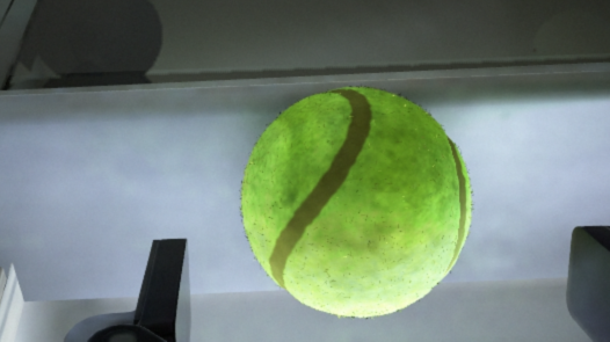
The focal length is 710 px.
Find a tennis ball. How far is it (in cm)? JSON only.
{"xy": [317, 210], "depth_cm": 17.2}
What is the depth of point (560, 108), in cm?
22.5
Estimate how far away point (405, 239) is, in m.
0.17
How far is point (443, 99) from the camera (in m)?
0.22
